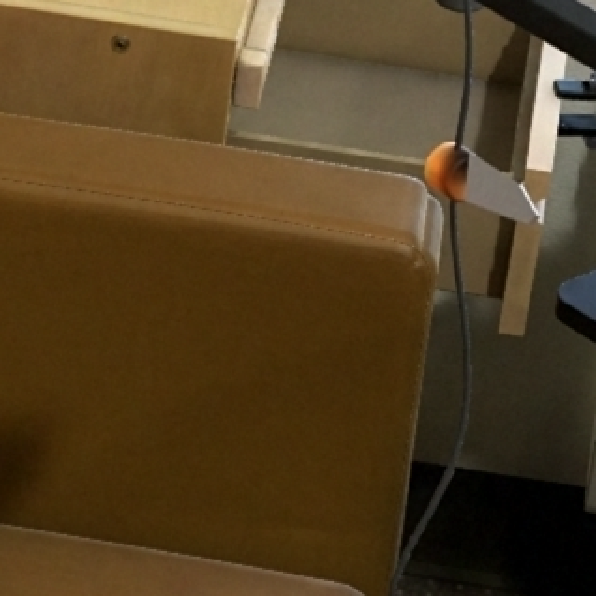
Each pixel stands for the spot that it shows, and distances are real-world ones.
distance from the spot at pixel (81, 372) to the spot at pixel (310, 551) is roughly 0.7 feet
distance from the spot at pixel (102, 47) to the spot at pixel (182, 544) is roughly 1.2 feet
distance from the spot at pixel (372, 117) to the spot at pixel (90, 465) is roughly 1.6 feet
In camera coordinates, the spot at pixel (182, 544) has a depth of 10.8 feet.
The spot at pixel (81, 372) sits 10.6 feet from the camera.
